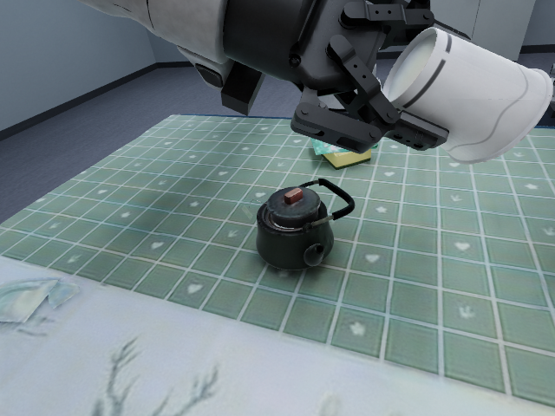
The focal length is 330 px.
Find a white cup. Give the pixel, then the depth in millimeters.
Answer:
(443, 65), 202 millimeters

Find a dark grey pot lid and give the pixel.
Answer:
(293, 204)

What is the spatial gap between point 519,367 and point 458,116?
0.218m

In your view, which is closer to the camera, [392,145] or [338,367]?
[338,367]

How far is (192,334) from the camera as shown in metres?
0.332

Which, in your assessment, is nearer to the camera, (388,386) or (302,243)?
(388,386)

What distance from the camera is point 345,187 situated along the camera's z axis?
0.514 m

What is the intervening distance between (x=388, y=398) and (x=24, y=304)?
405 millimetres

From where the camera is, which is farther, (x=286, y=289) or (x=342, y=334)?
(x=286, y=289)

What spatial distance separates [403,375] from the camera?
27.7cm

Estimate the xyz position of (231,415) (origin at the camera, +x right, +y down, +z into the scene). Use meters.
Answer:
(-0.038, 0.170, 0.267)

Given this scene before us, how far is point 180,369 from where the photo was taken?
30.3 cm

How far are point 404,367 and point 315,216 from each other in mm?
166

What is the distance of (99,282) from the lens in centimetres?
40.5

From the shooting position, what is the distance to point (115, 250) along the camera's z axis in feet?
1.486

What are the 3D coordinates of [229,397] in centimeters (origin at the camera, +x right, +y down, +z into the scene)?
(-4.1, 16.2, 27.8)

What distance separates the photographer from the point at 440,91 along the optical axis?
0.208 m

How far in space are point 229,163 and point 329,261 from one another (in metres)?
0.316

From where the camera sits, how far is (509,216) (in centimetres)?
42.0
